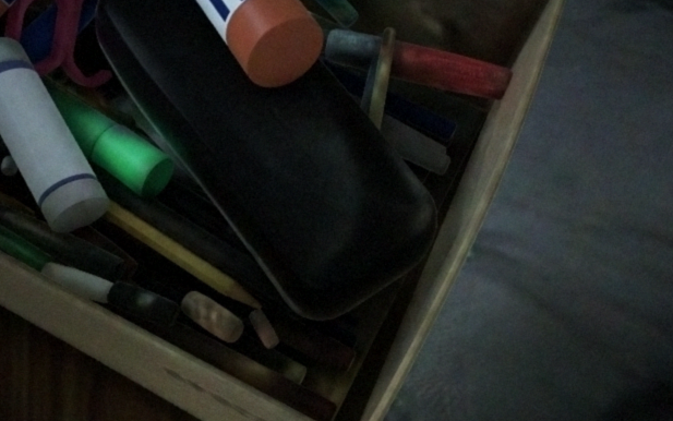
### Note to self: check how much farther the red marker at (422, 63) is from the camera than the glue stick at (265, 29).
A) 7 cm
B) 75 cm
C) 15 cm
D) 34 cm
A)

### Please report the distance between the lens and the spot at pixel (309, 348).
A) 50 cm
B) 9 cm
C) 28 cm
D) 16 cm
C)

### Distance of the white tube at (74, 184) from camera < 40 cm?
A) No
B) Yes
B)

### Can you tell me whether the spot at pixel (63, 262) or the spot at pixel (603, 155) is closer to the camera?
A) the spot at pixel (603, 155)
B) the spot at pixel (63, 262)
B)

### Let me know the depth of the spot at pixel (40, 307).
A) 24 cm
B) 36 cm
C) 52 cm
A)

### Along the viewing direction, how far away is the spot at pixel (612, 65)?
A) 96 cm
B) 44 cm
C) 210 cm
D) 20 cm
A)

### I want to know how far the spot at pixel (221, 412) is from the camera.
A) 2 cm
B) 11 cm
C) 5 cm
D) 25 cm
D)

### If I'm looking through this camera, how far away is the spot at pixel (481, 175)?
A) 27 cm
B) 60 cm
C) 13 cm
A)

